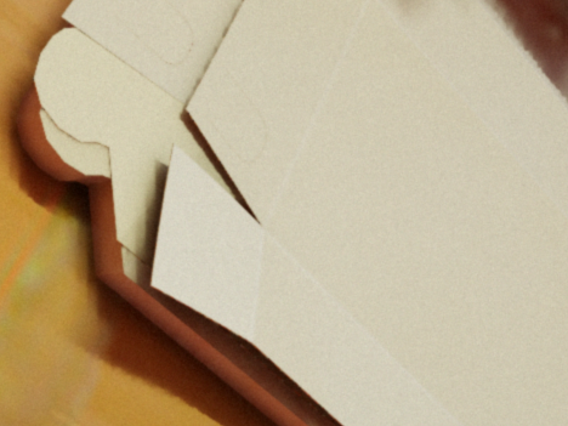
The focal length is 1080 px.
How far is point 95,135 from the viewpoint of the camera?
264mm

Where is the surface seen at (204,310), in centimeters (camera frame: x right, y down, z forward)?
(-1.9, 2.3, 25.5)

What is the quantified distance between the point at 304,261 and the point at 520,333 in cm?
10.4

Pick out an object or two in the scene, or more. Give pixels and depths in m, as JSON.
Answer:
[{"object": "brown cardboard box", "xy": [463, 308], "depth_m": 0.347}]

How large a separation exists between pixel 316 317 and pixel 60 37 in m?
0.099

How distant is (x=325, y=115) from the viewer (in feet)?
1.071

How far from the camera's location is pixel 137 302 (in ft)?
0.892

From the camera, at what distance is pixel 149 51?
286mm

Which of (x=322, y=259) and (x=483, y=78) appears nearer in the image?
(x=322, y=259)

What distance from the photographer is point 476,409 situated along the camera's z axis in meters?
0.335

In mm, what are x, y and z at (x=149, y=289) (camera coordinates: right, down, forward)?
(-32, 19, 262)

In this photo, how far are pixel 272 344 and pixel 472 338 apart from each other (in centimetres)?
9.9

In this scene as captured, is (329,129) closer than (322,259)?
No

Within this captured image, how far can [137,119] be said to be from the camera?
0.275 meters

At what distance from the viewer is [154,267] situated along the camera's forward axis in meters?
0.248

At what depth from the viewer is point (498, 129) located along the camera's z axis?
39.7 cm

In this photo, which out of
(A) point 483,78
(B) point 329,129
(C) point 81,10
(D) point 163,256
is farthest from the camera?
(A) point 483,78

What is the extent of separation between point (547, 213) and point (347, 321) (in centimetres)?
13.3
